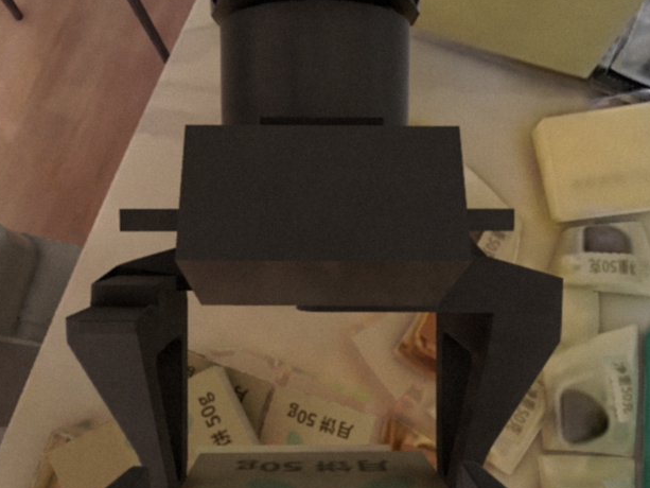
[request] what is distance of the pale yellow block at [600, 180] to the camera
[reply] 634 millimetres.
[request] How much is the distance from the point at [128, 311] to the pale yellow block at [600, 180]?
[reply] 580 millimetres.
[request] whether the packaged pastry at [605, 262] is farther from the viewer than the point at [331, 260]
Return a boolean.
[reply] True
[request] Which is the more distant of the point at [499, 199] and the point at [128, 311]?
[reply] The point at [499, 199].
[request] How much depth separates the point at [391, 92] from the point at [611, 227]?
[reply] 446 millimetres.
[request] Now find how far the point at [611, 227] is from the packaged pastry at [605, 262].
[reply] 37 millimetres.
[request] Is the point at [98, 485] more in the foreground than the point at [564, 365]? Return a boolean.
[reply] True
